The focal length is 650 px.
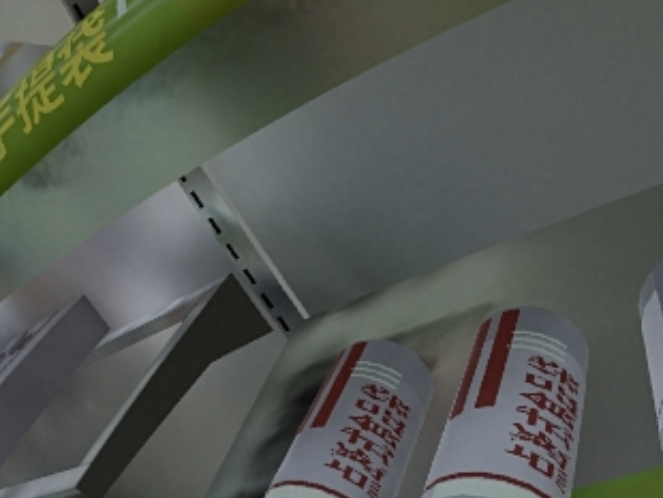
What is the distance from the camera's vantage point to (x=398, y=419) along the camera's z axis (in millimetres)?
279

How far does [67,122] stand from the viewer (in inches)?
8.50

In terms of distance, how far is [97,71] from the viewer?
0.20 meters

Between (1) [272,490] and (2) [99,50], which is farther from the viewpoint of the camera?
(1) [272,490]

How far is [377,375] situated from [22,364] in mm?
371

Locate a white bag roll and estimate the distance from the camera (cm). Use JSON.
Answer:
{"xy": [478, 479], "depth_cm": 19.0}

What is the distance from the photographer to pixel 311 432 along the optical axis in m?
0.27

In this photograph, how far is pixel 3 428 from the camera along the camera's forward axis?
0.48 m

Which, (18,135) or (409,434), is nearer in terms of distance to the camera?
(18,135)

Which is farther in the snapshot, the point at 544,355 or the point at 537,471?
the point at 544,355

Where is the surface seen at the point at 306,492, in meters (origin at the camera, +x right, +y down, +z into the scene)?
(-0.011, 0.093, 0.239)

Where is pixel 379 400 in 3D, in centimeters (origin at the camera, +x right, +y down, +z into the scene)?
(2.0, 6.6, 28.1)

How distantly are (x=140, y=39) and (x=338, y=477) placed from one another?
0.17 meters

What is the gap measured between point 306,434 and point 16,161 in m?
0.16

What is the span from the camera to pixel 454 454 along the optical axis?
0.21 meters

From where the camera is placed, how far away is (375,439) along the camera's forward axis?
0.870ft

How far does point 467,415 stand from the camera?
8.68 inches

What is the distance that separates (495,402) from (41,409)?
0.44 metres
